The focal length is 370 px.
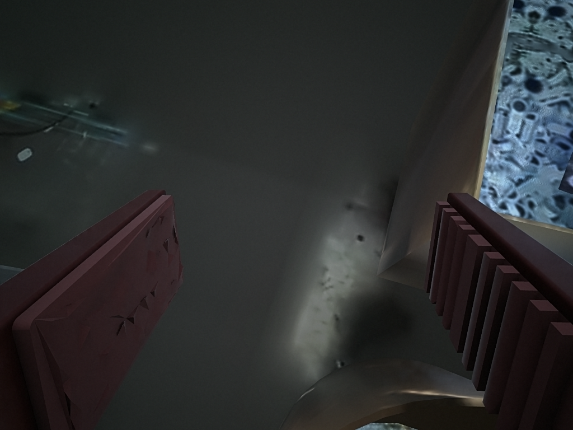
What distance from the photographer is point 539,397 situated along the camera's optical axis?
40 millimetres

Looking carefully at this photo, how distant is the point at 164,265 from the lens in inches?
2.86

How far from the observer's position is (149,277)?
0.066 meters

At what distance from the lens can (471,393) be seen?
436 millimetres

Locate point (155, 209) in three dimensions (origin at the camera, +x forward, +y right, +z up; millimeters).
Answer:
(70, -25, 1)

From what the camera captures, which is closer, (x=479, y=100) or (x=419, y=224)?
(x=479, y=100)

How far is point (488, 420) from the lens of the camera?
0.776m

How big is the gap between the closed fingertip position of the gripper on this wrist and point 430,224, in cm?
42.9

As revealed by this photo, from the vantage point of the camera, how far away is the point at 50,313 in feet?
0.136

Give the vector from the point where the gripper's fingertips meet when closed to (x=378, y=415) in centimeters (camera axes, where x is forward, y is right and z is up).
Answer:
(33.4, 9.9, -21.8)

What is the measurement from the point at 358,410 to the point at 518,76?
462 millimetres

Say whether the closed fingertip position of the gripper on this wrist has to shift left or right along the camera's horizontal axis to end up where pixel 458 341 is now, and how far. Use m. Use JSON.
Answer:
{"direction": "right", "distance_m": 0.025}

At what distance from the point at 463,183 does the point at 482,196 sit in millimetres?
85

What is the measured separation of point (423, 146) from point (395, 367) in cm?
40.6

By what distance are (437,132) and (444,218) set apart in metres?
0.575

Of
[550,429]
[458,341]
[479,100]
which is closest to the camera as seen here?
[550,429]

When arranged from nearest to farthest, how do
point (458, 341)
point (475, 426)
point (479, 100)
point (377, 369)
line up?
point (458, 341) < point (479, 100) < point (377, 369) < point (475, 426)

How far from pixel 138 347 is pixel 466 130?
437 millimetres

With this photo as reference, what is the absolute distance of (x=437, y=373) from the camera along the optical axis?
0.617 meters

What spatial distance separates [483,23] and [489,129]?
218 millimetres

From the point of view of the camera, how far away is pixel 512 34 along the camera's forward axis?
19.40 inches

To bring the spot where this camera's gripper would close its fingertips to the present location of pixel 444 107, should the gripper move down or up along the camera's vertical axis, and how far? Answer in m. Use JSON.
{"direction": "up", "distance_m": 0.176}

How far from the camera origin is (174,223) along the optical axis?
8.0 centimetres

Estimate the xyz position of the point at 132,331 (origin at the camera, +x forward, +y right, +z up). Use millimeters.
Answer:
(60, -25, -19)

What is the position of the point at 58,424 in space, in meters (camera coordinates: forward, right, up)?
(0.043, -0.026, -0.024)

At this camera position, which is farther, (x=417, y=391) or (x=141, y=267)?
(x=417, y=391)

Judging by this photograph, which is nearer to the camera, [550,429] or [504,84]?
[550,429]
